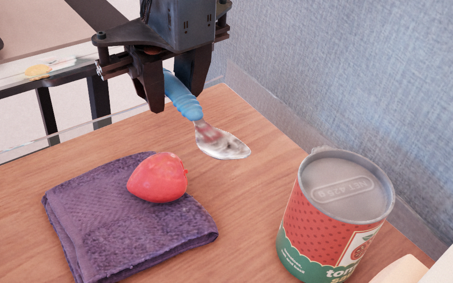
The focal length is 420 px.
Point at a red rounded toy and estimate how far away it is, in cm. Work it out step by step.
Location: (165, 183)
Endpoints: (148, 201), (173, 153)
Apparent span = √((173 - 148)² + (201 - 153)²) = 54 px
Actual span ≈ 4.1 cm
Depth = focal length × actual span / apparent span = 420 × 4.1 / 54 = 31.9 cm
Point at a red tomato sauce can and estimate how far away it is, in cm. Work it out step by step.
Location: (329, 178)
Endpoints: (291, 274), (364, 157)
Apparent span = √((364 - 291)² + (274 - 157)²) = 138 px
Actual span ≈ 10.2 cm
Depth = focal length × actual span / apparent span = 420 × 10.2 / 138 = 31.0 cm
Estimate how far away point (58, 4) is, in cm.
57.4
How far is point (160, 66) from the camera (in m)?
0.28
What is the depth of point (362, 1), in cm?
40.5
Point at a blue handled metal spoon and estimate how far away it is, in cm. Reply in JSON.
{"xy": [212, 144], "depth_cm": 28.9}
